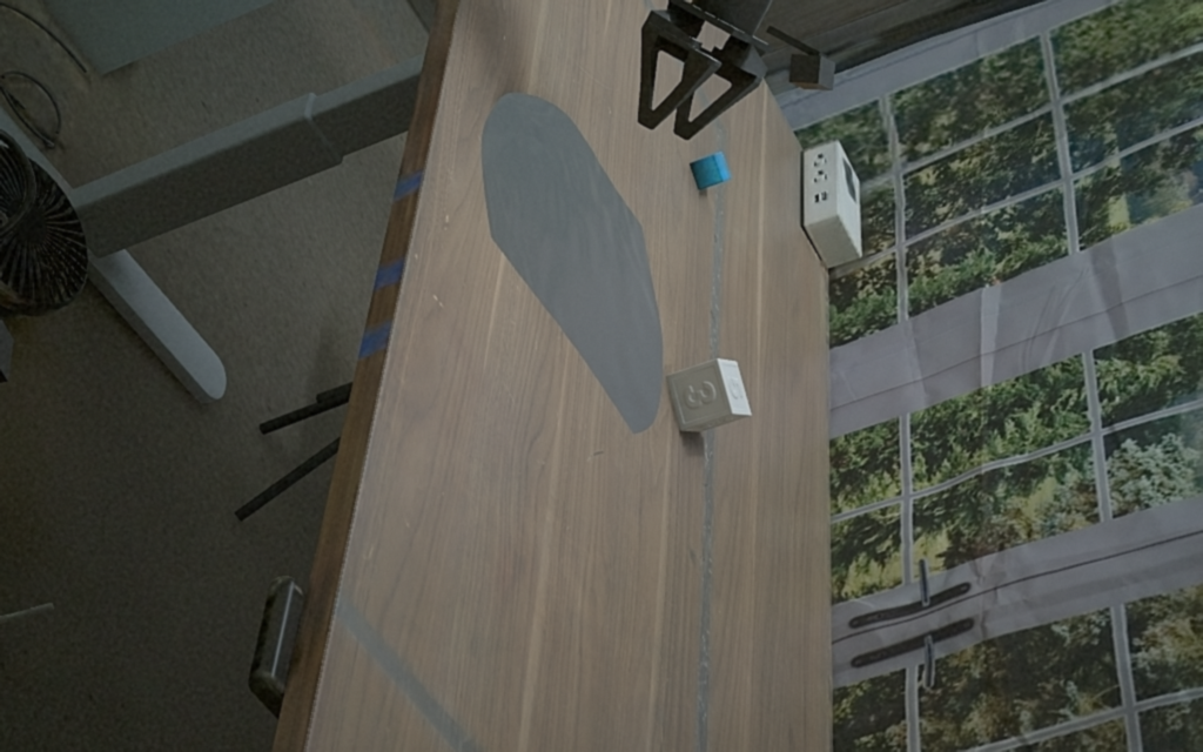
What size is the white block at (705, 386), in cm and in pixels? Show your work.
Physical size: about 6.0 cm
Edge pixels: (698, 364), (718, 426)
Apparent size = sqrt((718 - 698)^2 + (426 - 364)^2) = 65 px
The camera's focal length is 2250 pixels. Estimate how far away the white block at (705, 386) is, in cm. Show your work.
Distance from the camera = focal length * physical size / apparent size = 2250 * 6.0 / 65 = 207.7 cm
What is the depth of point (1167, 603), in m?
2.000
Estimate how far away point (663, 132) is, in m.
2.184
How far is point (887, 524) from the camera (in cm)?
224.5
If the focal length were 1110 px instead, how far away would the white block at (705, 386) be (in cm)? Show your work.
Distance from the camera = focal length * physical size / apparent size = 1110 * 6.0 / 65 = 102.5 cm
